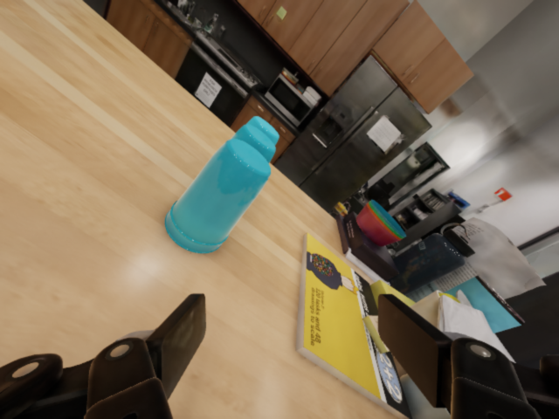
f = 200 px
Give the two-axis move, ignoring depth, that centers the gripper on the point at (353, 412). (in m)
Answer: Right 0.075 meters, down 0.174 meters.
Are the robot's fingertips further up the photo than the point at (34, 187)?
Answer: No.
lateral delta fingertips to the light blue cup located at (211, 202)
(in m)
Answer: Left 0.070 meters.
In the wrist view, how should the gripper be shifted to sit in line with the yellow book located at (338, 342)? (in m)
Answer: Right 0.070 meters, down 0.123 meters.
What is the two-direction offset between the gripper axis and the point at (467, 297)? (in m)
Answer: Right 0.338 meters, down 0.114 meters.
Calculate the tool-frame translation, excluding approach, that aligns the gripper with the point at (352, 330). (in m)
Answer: Right 0.102 meters, down 0.130 meters.
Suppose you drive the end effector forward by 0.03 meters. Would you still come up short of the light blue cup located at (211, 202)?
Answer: Yes.
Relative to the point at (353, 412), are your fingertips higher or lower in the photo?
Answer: Higher.
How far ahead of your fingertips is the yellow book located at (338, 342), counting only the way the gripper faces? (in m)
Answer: 0.146 meters.
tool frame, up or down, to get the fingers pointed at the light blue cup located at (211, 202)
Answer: Up.
